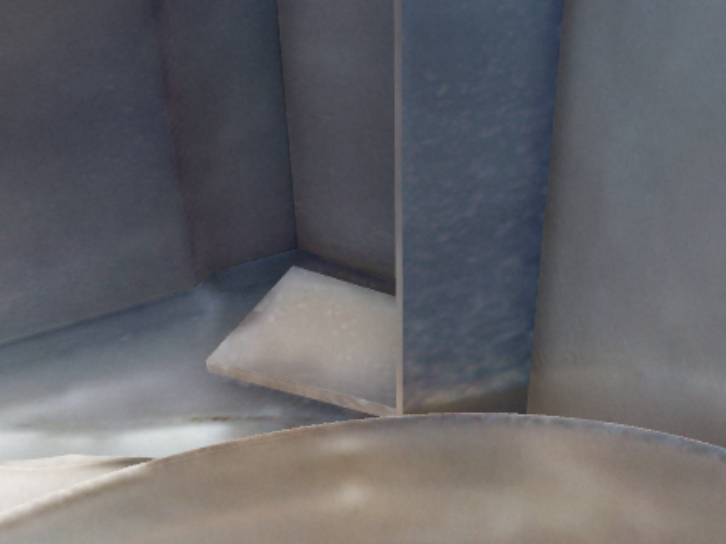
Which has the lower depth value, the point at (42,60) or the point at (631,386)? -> the point at (631,386)
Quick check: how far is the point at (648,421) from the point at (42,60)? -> 9 centimetres
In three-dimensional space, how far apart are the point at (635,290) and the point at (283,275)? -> 9 centimetres
